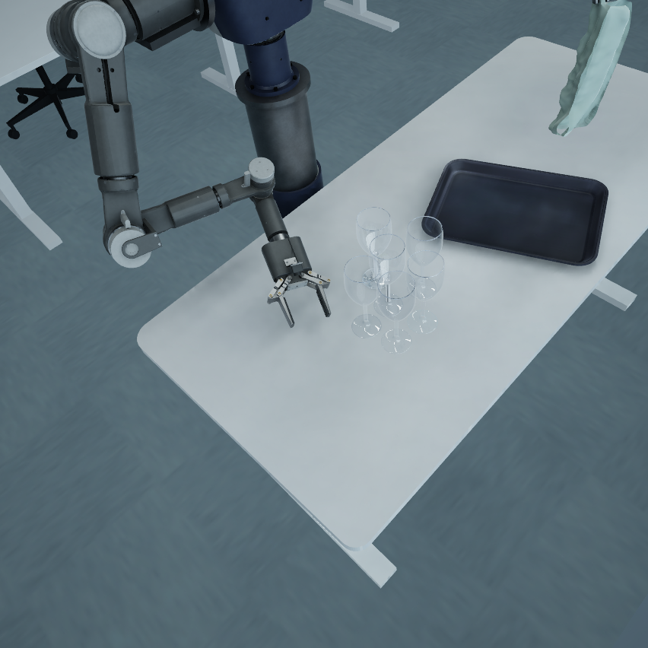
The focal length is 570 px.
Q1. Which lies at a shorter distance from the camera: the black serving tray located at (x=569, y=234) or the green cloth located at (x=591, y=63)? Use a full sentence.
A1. In the depth comparison of the black serving tray located at (x=569, y=234) and the green cloth located at (x=591, y=63), the closer one is the green cloth.

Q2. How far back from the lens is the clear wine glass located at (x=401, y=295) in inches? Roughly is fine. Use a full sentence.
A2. Seen from the camera, the clear wine glass located at (x=401, y=295) lies at a depth of 46 inches.

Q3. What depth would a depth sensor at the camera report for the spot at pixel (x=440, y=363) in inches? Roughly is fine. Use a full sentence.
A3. The distance from the camera to the spot at pixel (x=440, y=363) is 47 inches.

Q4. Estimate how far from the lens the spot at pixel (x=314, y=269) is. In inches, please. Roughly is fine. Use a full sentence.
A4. The z-distance from the camera to the spot at pixel (x=314, y=269) is 55 inches.

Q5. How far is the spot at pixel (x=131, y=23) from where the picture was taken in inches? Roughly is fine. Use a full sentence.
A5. As far as I can tell, the spot at pixel (x=131, y=23) is 41 inches from the camera.

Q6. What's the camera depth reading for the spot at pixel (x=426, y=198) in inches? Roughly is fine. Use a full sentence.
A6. The spot at pixel (x=426, y=198) is at a depth of 59 inches.

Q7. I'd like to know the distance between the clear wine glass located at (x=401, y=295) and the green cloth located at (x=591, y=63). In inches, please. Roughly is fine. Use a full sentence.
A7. The clear wine glass located at (x=401, y=295) and the green cloth located at (x=591, y=63) are 22 inches apart.

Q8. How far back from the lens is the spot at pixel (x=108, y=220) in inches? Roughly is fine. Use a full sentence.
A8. The depth at the spot at pixel (x=108, y=220) is 43 inches.

